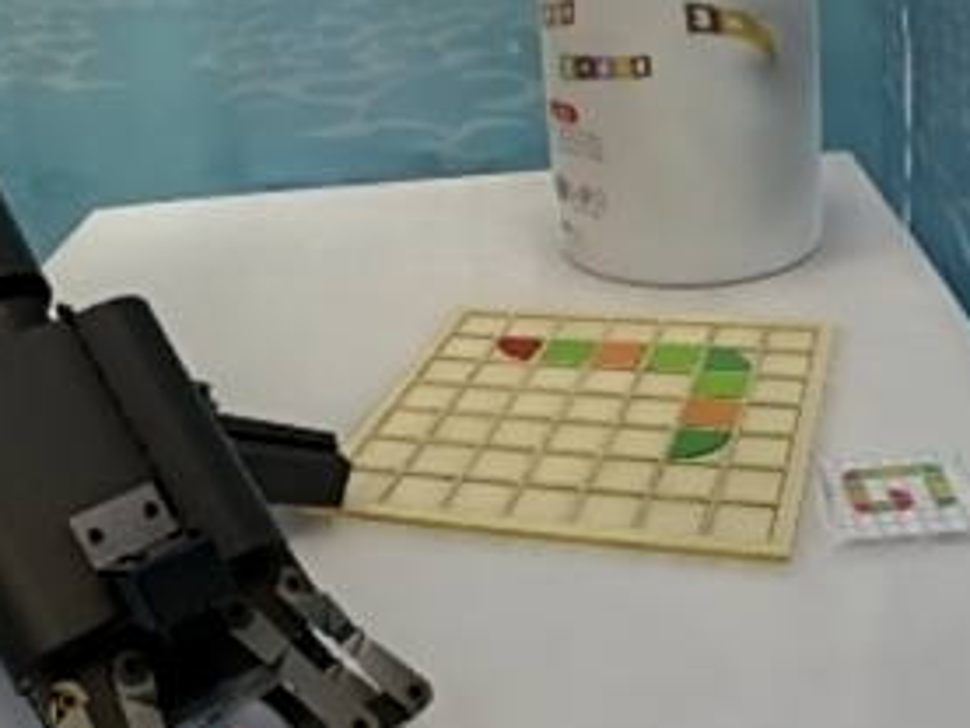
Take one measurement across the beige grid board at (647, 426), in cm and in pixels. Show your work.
True size ~ 22.2 cm
Opposite edges: (375, 402), (811, 442)
Apparent size = sqrt((811 - 375)**2 + (442 - 402)**2) = 438 px
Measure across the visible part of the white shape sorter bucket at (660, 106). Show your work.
True size ~ 16.5 cm
Opposite edges: (550, 119), (818, 109)
Apparent size = sqrt((818 - 550)**2 + (119 - 109)**2) = 268 px
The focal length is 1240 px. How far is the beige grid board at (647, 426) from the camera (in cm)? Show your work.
Depth = focal length * true size / apparent size = 1240 * 22.2 / 438 = 62.8 cm
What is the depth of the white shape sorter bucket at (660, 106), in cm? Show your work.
Depth = focal length * true size / apparent size = 1240 * 16.5 / 268 = 76.3 cm
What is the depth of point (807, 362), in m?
0.636
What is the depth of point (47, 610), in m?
0.311
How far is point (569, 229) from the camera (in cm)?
78.1
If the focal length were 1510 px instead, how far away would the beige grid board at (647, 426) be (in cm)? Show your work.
Depth = focal length * true size / apparent size = 1510 * 22.2 / 438 = 76.5 cm
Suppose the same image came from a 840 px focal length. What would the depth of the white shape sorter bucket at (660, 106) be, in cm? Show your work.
Depth = focal length * true size / apparent size = 840 * 16.5 / 268 = 51.7 cm
